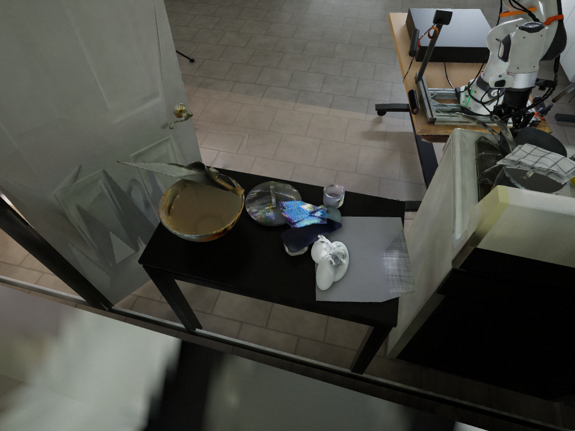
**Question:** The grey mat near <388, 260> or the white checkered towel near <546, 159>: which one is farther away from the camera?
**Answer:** the grey mat

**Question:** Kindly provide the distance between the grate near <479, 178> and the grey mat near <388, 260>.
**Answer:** 41.6 cm

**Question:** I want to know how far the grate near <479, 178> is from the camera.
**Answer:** 117.6 cm

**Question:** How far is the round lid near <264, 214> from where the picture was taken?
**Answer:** 129.2 cm

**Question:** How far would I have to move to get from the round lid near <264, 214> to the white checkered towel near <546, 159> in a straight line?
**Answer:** 89.0 cm

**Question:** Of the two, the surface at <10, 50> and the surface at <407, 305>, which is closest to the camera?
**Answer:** the surface at <10, 50>

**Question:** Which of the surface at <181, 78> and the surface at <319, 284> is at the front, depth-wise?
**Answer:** the surface at <319, 284>

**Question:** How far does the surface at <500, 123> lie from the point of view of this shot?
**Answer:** 112.4 cm

